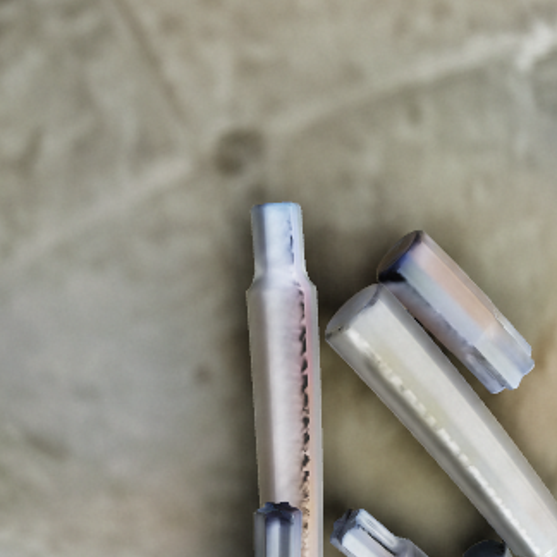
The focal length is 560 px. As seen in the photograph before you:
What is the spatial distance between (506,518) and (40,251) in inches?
3.71

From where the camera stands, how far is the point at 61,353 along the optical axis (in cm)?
9.2

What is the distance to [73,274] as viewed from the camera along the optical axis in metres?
0.09

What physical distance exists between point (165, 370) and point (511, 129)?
0.08 meters

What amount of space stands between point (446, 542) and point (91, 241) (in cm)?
8.8

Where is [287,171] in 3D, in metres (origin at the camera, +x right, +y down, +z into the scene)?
(0.002, -0.018, 0.094)

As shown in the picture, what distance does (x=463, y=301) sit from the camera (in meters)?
0.09

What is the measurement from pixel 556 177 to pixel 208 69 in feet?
0.21

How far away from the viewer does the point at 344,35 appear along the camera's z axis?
94 mm

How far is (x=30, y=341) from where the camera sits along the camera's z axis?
9.1 cm

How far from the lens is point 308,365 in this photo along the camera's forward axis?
8.7 cm

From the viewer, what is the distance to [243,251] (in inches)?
3.71

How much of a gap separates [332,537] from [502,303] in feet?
0.17

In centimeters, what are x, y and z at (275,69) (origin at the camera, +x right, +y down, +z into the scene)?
(0.0, -3.6, 9.3)

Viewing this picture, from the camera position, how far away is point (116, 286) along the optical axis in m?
0.09

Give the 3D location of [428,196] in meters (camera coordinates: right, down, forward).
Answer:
(0.026, -0.015, 0.097)

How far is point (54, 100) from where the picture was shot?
88 millimetres
